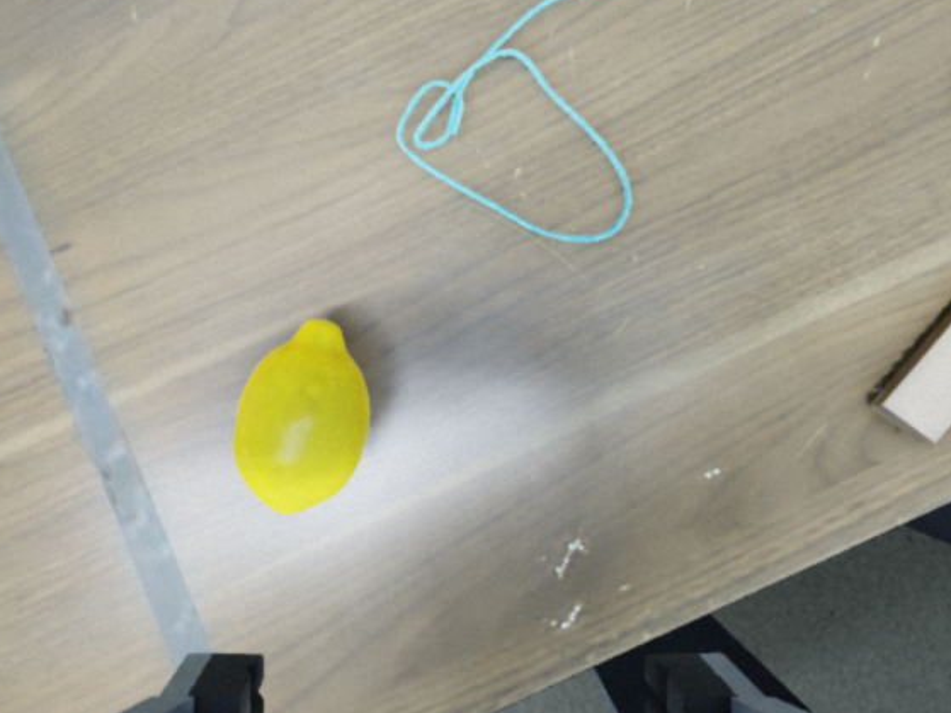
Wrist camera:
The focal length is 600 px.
Planning a pinch grasp on the toy lemon: how wide is it? Tell me briefly. The toy lemon: about 5.7 cm.
At what distance from the camera does the toy lemon appear? Tell me briefly. That's 25.0 cm.
